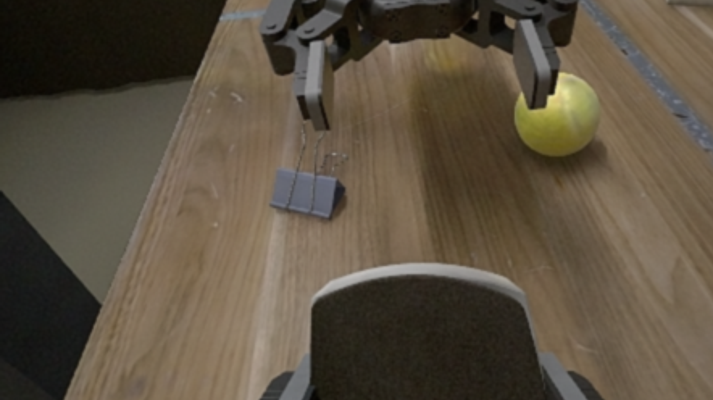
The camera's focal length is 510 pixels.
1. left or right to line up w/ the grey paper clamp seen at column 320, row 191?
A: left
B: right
A: left
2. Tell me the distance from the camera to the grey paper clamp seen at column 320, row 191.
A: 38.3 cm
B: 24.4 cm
A: 38.3 cm
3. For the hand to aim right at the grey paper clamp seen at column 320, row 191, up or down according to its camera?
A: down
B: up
B: up
